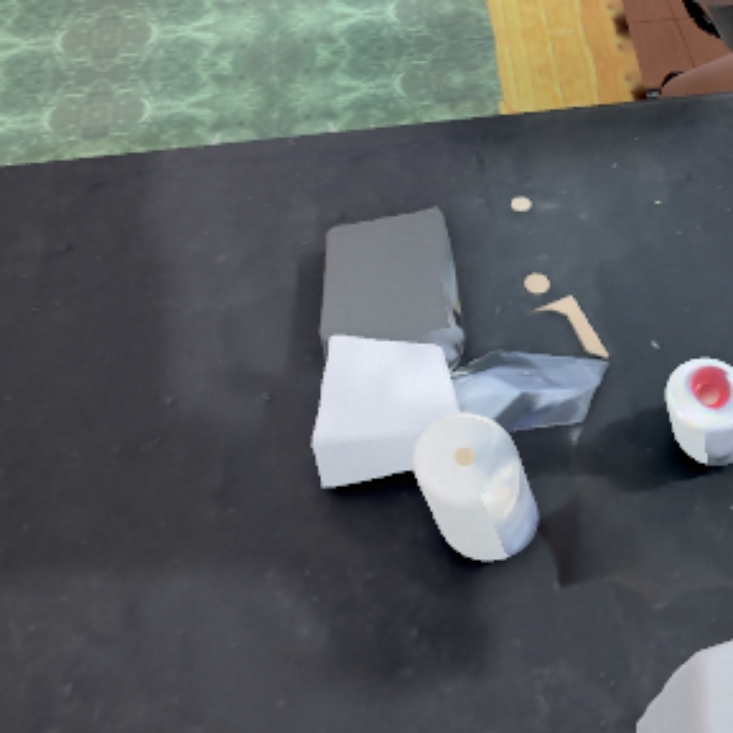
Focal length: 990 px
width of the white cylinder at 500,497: 5.7 centimeters
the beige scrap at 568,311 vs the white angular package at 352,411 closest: the white angular package
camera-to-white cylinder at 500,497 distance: 54.7 centimeters
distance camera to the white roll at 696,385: 60.6 centimeters
